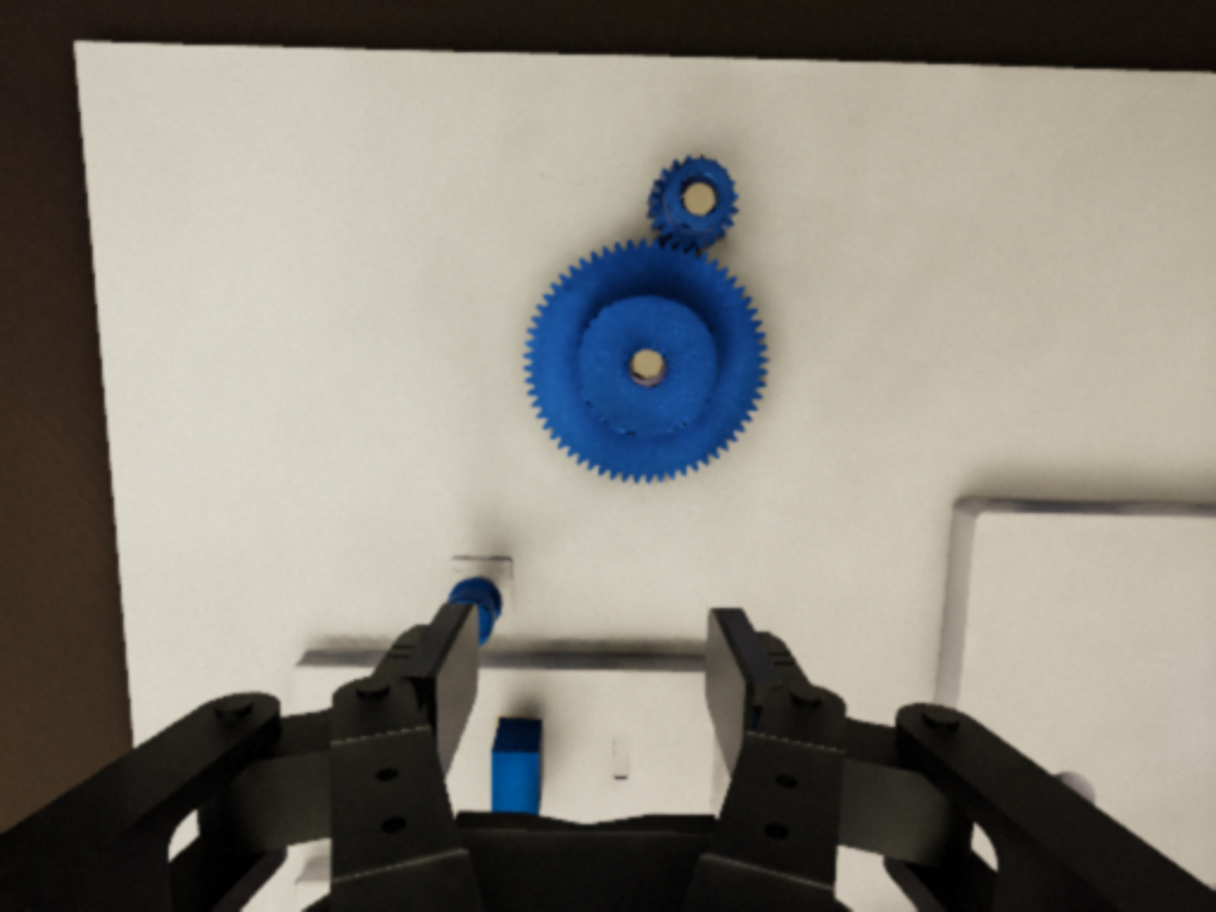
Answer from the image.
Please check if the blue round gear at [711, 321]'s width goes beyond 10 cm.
no
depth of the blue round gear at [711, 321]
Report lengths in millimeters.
About 180 mm.
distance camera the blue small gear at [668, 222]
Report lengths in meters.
It's roughly 0.176 m from the lens.
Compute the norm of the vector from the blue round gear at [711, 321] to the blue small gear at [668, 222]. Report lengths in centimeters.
The distance is about 2.6 cm.
